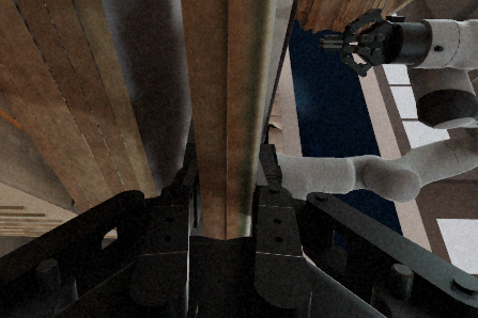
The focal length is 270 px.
How far do you have to raise or lower the gripper, in its own frame, to point straight at the surface at (x=152, y=147)?
Answer:
Offset is 0.3 cm up.
How far do you have to raise or lower the gripper, in its own frame, to point straight at the surface at (x=41, y=189)?
Answer:
Offset is 2.7 cm down.
How far do you have to raise or lower the gripper, in its own frame, to point straight at the surface at (x=57, y=91)?
Answer:
Offset is 4.9 cm up.
Relative to where the hand is now, is the surface at (x=152, y=147) left or right?
Answer:
For the surface at (x=152, y=147), it's left.
Align with the surface at (x=41, y=189): left or right?
Answer:
Left, judging by the image.
Does the surface at (x=57, y=91) lie left or right of the jaws?
Answer:
The answer is left.
